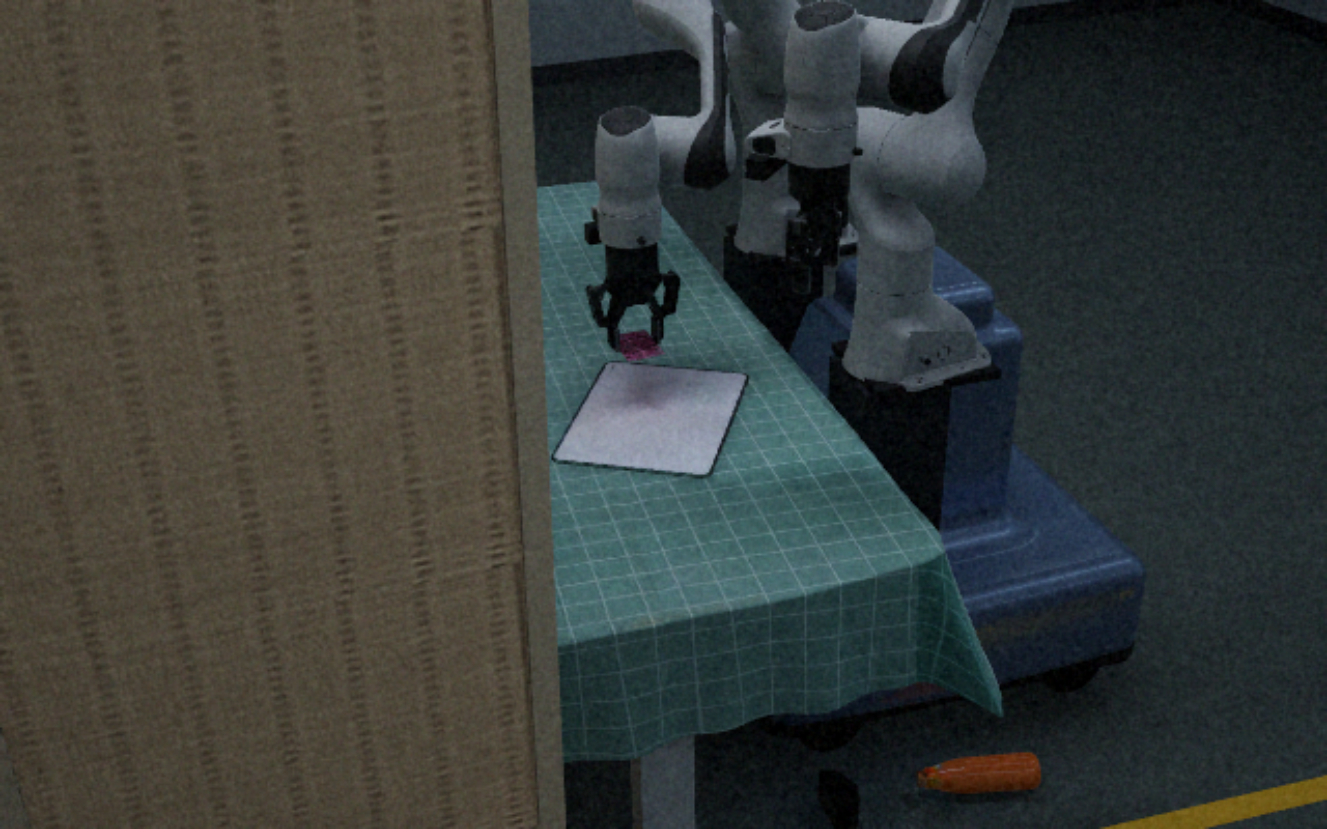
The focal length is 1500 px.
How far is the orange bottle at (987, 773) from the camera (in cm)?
251.6
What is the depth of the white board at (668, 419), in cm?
221.2
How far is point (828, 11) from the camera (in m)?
1.708
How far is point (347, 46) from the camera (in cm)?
107.1
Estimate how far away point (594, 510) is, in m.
1.961
